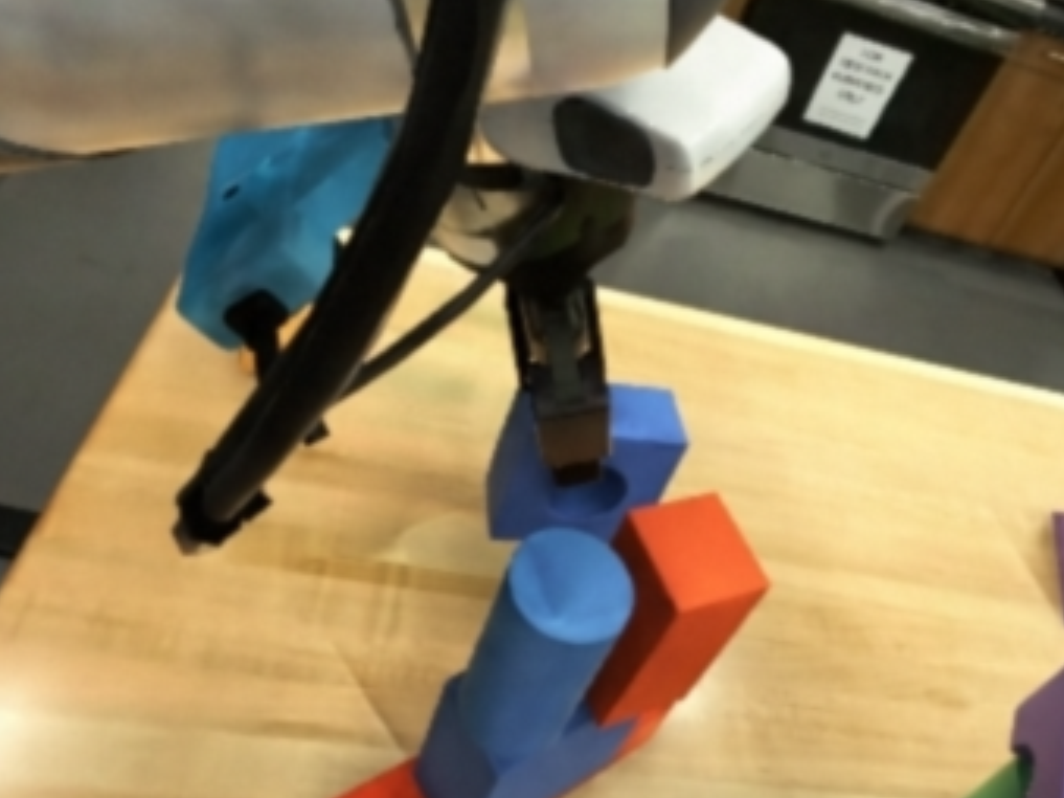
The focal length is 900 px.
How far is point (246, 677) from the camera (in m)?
0.394
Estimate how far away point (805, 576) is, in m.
0.540
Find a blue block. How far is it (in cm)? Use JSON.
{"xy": [528, 658], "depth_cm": 25.4}
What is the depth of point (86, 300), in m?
1.752
